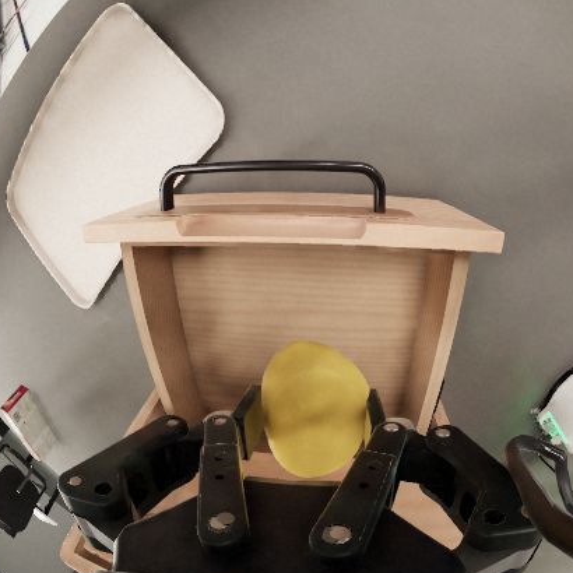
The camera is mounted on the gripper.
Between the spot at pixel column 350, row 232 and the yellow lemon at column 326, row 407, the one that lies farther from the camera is the spot at pixel column 350, row 232.
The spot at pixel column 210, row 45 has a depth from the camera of 10.6 in.
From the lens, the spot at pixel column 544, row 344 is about 14.0 in away.
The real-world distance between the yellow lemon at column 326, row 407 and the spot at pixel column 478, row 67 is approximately 14.1 in.
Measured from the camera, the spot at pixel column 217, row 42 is 10.5 in away.
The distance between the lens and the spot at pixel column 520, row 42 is 8.0 in.
